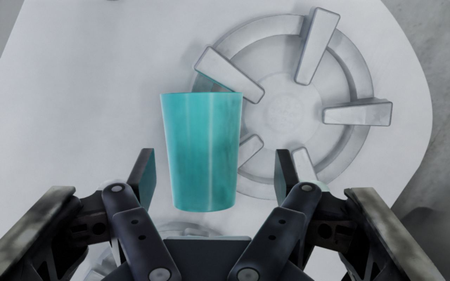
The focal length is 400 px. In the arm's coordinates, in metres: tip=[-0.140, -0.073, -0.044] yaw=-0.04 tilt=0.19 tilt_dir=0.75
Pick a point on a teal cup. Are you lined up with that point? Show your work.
Teal cup: at (203, 173)
Going straight down, the gripper lands at: (214, 155)
Gap right in the picture: about -0.007 m
Gap up in the picture: about -0.010 m
Picture right, in the arm's axes = (cos(yaw), sin(yaw)) = (cos(-0.04), sin(-0.04)) = (0.999, -0.040)
Picture up, in the arm's axes = (-sin(yaw), cos(yaw)) = (0.040, 0.999)
Move = gap right * picture right + gap up * picture up = -0.007 * (0.999, -0.040) + (-0.010) * (0.040, 0.999) = (-0.007, -0.010) m
Target = tip + move = (-0.140, -0.073) + (-0.007, -0.010) = (-0.147, -0.083) m
Length of the move = sqrt((-0.007)^2 + (-0.010)^2) = 0.012 m
Lined up (within 0.02 m)? 0.012 < 0.02, so yes
